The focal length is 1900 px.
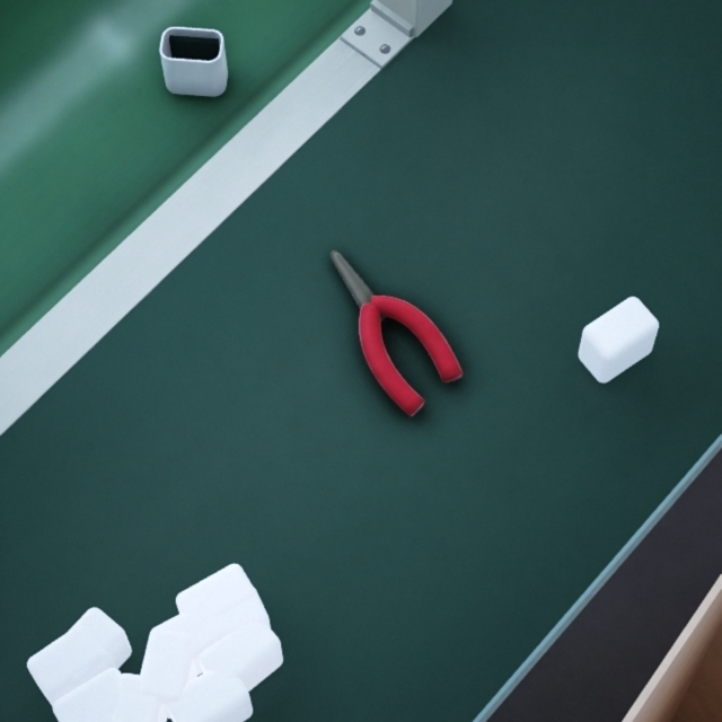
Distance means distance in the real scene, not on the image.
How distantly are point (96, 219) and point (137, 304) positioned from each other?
0.237 ft

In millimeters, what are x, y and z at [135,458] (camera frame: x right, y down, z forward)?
(-143, 62, 1203)

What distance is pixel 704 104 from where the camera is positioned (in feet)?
4.308

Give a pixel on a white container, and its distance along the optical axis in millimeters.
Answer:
[205, 73], 1296 millimeters

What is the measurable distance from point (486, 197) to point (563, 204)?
5.2 centimetres

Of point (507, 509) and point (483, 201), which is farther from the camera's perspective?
point (483, 201)

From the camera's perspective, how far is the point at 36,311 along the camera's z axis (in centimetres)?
125.1

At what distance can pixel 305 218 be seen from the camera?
4.191 ft

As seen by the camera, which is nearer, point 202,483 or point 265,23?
point 202,483

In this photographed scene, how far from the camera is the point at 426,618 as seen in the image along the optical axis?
1155mm

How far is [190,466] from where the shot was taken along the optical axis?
1.200 metres

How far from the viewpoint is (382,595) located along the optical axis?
1162 mm

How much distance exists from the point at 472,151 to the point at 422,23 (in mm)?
105

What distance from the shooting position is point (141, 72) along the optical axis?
52.43 inches

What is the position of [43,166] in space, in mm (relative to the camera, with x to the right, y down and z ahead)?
(-218, -133, 1299)

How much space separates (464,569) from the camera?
116.8 centimetres

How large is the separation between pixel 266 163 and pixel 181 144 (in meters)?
0.062

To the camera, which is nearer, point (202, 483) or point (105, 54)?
point (202, 483)
